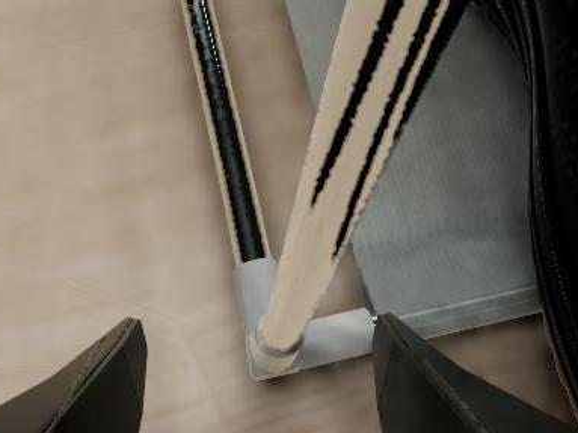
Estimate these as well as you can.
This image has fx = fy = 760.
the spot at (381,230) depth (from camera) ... 21.4 centimeters.
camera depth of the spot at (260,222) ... 21.0 centimeters.
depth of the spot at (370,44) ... 6.4 centimeters.
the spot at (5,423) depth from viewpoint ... 9.2 centimeters.
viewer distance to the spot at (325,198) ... 9.4 centimeters.
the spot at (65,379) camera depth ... 10.8 centimeters.
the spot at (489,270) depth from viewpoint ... 20.8 centimeters.
